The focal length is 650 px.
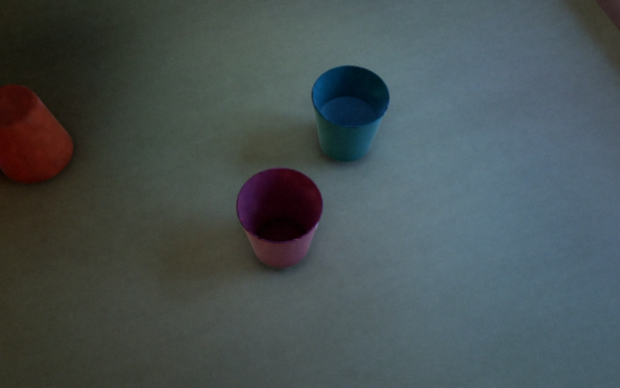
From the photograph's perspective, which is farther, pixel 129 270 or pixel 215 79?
pixel 215 79

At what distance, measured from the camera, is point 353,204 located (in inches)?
26.09

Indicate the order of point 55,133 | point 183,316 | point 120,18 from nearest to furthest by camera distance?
point 183,316 < point 55,133 < point 120,18

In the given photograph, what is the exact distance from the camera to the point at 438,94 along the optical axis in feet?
2.41

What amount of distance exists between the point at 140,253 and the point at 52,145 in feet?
0.47

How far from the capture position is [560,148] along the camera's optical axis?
703mm

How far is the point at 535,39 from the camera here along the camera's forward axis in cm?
78.1

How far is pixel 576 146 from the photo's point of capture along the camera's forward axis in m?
0.70

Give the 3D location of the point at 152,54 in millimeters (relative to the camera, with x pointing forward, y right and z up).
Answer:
(756, -183, 162)

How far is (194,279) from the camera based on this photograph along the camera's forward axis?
2.030 feet

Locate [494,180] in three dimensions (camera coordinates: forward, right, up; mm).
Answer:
(681, 193, 14)

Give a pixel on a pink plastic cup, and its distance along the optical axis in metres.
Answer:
[278, 228], 0.644 metres

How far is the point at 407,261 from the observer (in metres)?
0.63

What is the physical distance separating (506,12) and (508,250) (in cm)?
32.6

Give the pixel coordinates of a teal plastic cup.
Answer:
(339, 90)

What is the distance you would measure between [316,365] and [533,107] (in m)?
0.38

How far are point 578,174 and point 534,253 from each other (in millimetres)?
112

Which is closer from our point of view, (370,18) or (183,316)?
(183,316)

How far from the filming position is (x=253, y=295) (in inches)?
24.09
